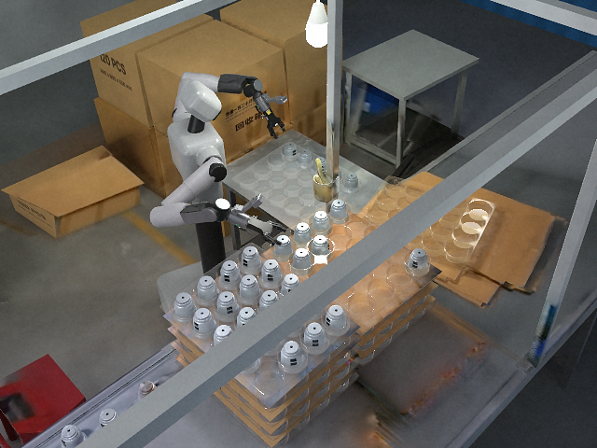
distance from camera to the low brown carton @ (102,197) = 421 cm.
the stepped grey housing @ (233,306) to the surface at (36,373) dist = 127 cm.
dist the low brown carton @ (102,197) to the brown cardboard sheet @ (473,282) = 242 cm.
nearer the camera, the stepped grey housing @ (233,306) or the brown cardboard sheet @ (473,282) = The stepped grey housing.
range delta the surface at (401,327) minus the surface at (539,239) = -42 cm.
